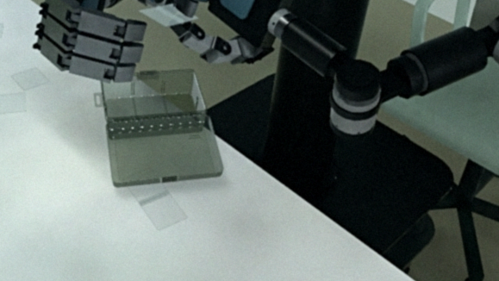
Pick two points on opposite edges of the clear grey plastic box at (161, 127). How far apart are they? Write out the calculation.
True size ≈ 16.5 cm
Opposite edges: (107, 140), (209, 117)
Size in pixels = √((209 − 107)² + (140 − 117)²) = 105 px
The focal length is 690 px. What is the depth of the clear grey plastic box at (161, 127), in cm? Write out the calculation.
Depth = focal length × true size ÷ size in pixels = 690 × 16.5 ÷ 105 = 108.4 cm
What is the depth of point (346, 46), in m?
1.321
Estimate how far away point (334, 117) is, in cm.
98.7
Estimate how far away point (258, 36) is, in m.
1.039
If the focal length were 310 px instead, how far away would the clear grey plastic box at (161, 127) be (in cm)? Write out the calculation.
Depth = focal length × true size ÷ size in pixels = 310 × 16.5 ÷ 105 = 48.7 cm
